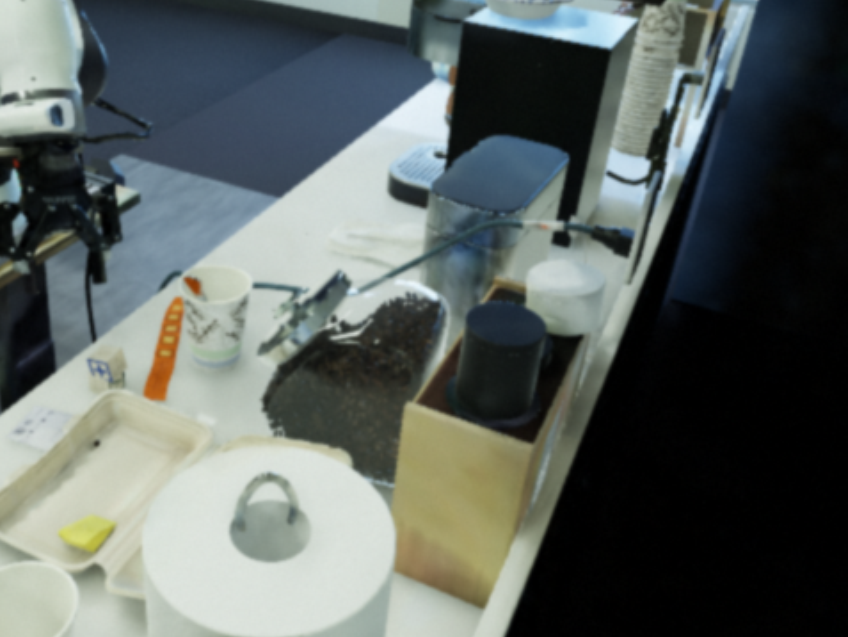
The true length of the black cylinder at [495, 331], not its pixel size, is 10.7 centimetres.
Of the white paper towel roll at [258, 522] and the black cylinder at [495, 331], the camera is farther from the black cylinder.
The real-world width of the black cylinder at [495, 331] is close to 6.5 centimetres.
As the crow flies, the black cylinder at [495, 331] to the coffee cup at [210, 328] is 43.5 centimetres.
